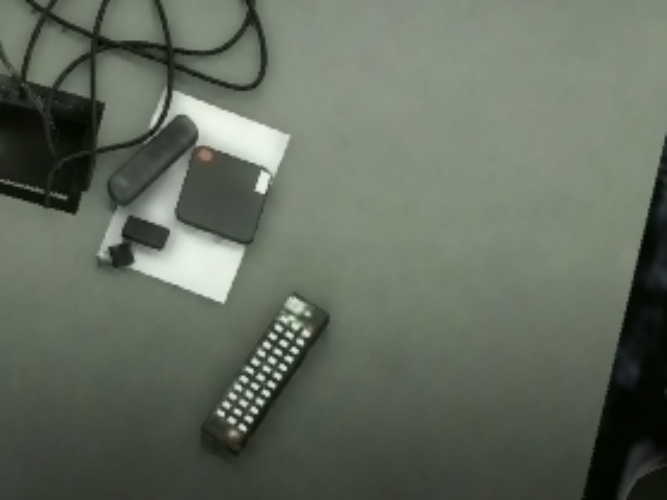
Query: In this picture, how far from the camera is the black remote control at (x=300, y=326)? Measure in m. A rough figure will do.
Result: 4.6 meters
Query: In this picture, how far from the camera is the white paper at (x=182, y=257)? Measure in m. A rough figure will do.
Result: 4.6 meters
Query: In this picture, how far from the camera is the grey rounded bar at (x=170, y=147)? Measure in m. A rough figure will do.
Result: 4.6 meters
